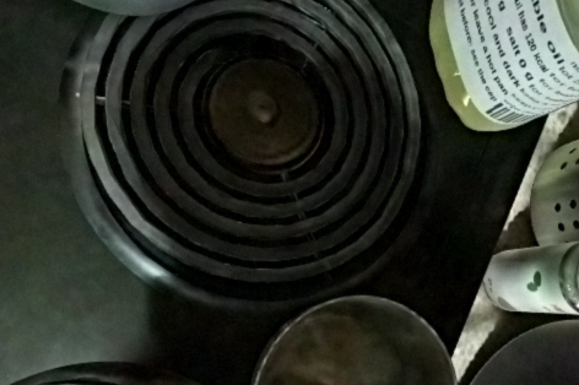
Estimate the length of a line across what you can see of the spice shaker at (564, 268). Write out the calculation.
True size ≈ 4.4 cm
Edges: (564, 242), (564, 313)
Size in pixels = 313 - 242 = 71 px
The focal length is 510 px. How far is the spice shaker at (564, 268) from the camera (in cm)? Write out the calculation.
Depth = focal length * true size / size in pixels = 510 * 4.4 / 71 = 31.6 cm
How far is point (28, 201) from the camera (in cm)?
25.4
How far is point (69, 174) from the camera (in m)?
0.259
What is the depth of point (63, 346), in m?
0.254
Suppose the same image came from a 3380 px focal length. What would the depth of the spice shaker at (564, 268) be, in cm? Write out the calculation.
Depth = focal length * true size / size in pixels = 3380 * 4.4 / 71 = 209.5 cm
